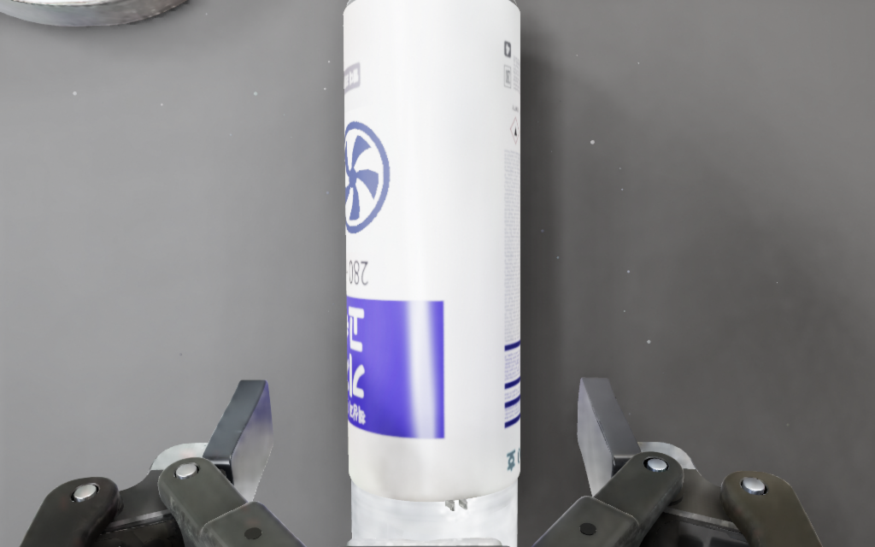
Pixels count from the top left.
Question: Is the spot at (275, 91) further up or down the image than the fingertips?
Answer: up

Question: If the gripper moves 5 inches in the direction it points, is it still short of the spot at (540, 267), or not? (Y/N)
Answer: N

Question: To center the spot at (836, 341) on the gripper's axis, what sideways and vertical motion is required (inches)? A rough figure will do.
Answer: 6 inches to the right, then 1 inch down

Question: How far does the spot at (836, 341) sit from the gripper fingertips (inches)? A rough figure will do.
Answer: 7 inches

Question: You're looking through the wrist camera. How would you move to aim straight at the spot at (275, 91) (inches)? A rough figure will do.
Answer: 2 inches to the left, then 3 inches up

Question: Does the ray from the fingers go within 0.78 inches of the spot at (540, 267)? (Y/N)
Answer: N

